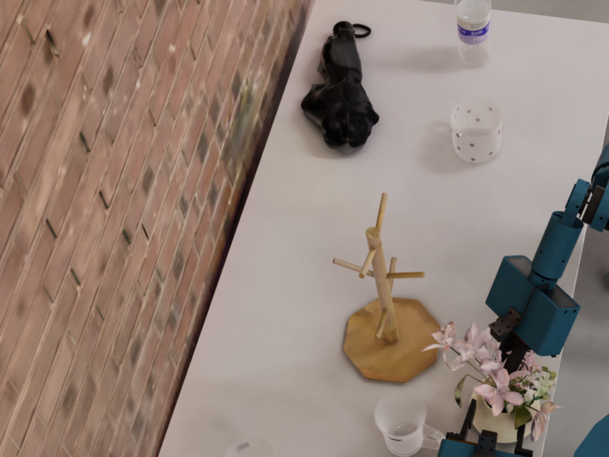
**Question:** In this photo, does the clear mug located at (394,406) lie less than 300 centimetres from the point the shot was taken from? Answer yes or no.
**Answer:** Yes

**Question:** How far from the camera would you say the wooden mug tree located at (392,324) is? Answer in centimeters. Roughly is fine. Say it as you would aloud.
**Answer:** Two hundred twenty-eight centimetres

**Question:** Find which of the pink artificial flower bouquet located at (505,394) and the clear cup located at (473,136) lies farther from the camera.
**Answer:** The clear cup

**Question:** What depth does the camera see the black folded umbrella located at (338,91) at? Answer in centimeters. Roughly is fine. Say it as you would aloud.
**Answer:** Two hundred fifty-six centimetres

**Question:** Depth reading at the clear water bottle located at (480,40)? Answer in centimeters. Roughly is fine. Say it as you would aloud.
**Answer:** Two hundred fifty-seven centimetres

